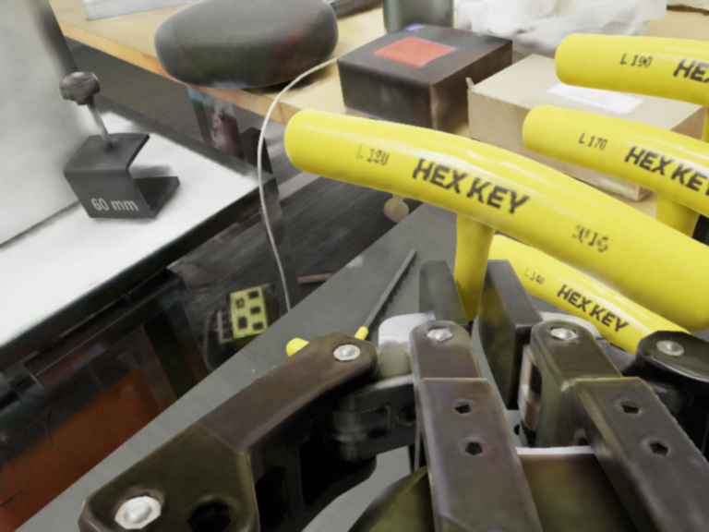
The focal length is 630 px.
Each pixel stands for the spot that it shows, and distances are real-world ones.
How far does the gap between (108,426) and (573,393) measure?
1397mm

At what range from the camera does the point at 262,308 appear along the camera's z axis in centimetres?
137.9

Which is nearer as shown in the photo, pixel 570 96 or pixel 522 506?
pixel 522 506

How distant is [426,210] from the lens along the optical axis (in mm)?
518

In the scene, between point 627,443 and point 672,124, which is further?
point 672,124

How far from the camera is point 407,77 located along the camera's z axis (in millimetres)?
539

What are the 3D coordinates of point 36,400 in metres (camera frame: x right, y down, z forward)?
(-0.714, 0.302, 1.424)

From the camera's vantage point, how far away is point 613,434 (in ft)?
0.288

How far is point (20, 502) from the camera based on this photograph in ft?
4.012

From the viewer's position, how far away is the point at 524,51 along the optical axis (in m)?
0.619

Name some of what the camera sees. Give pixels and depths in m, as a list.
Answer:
- yellow wrench [553,211]: 0.122 m
- black clamp [103,192]: 0.688 m

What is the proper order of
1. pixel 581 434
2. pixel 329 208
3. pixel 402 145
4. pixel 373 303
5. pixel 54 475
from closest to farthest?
pixel 581 434 → pixel 402 145 → pixel 373 303 → pixel 54 475 → pixel 329 208

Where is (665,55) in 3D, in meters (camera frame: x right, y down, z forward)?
(0.102, -0.069, 0.208)

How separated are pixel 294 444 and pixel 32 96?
0.690 m

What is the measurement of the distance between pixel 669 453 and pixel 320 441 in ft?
0.218

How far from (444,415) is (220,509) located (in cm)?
3.4

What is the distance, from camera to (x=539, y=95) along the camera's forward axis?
0.501 m

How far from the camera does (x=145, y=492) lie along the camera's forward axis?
0.276 ft
